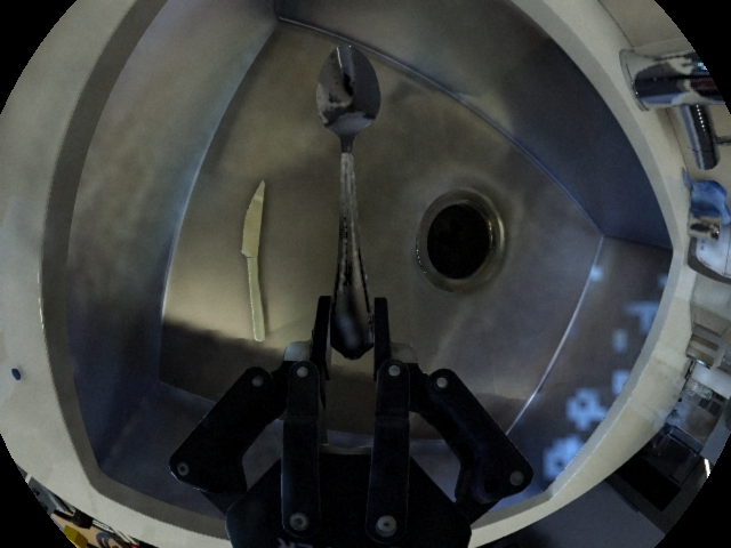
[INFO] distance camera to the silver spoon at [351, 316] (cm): 12.7
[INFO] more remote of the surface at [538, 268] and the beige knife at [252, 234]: surface at [538, 268]
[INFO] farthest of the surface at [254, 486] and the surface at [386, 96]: surface at [386, 96]
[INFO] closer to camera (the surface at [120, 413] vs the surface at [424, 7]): surface at [424, 7]
